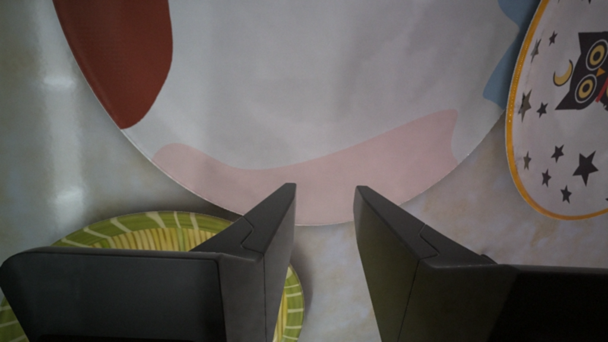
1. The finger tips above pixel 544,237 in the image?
Yes.
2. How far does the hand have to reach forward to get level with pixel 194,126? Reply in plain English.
Pixel 194,126 is 5.2 centimetres ahead.
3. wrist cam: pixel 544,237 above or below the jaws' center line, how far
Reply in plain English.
Approximately 11.4 centimetres down.
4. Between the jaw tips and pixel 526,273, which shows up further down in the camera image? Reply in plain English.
In the camera image, pixel 526,273 appears further down.
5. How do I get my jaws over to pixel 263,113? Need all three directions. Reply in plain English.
3.1 centimetres left, 1.6 centimetres up and 6.3 centimetres forward in the gripper frame.
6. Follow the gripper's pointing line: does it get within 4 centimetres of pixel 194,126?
No
